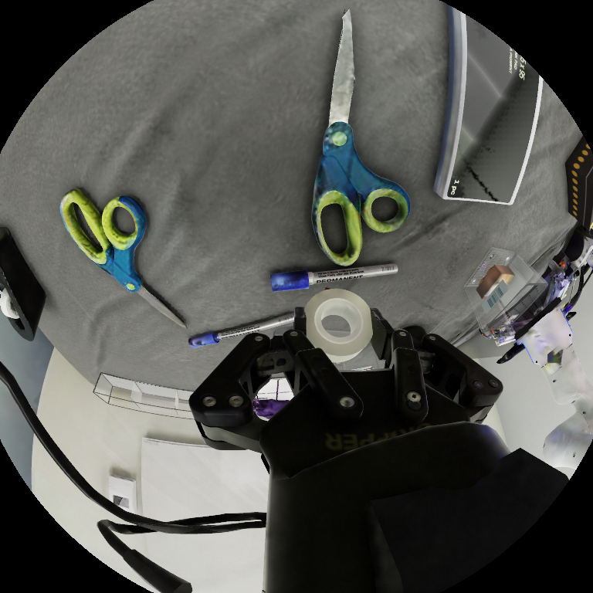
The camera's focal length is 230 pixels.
- The spot at (215, 414) is how far from the camera?
- approximately 6.7 cm
- Which is farther from the spot the photo was taken from, the spot at (535, 238) or the tape roll located at (343, 350)?
- the spot at (535, 238)
- Given the tray located at (178, 404) and the clear box located at (502, 303), return the one farther from the camera.
- the tray
- Is the spot at (98, 167) farther from the camera than the spot at (240, 404), or is it the other way around?
- the spot at (98, 167)
- What's the distance between the tape roll located at (343, 350) and the tray located at (178, 404)?
- approximately 47.5 cm
- the depth at the spot at (418, 262)?
- approximately 23.3 cm
